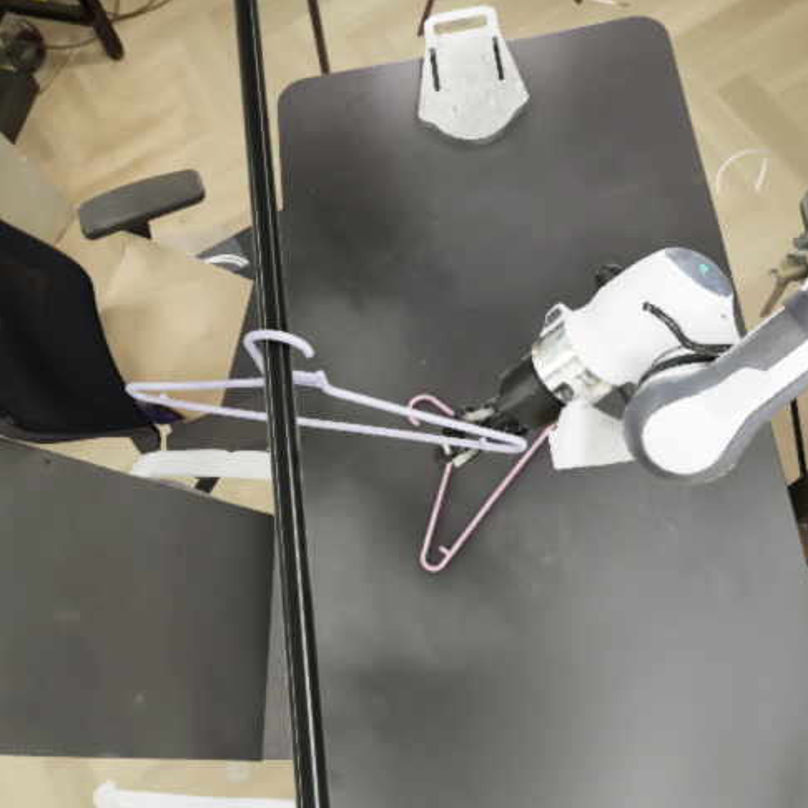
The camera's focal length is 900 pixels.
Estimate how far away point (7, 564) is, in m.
1.304
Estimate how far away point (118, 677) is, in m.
1.399
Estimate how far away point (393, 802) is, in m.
1.251
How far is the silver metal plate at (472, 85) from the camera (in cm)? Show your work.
True size ~ 17.1 cm
Opposite edges: (422, 76), (520, 76)
Size in the image = 520 - 422 = 98 px
Distance from the camera = focal length * true size / size in the image = 900 * 17.1 / 98 = 157.0 cm
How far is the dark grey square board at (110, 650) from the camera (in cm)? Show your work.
True size ~ 44.2 cm
Opposite edges: (93, 757), (140, 477)
Size in the image = sqrt((140 - 93)**2 + (757 - 477)**2) = 284 px
Distance from the camera = focal length * true size / size in the image = 900 * 44.2 / 284 = 140.1 cm
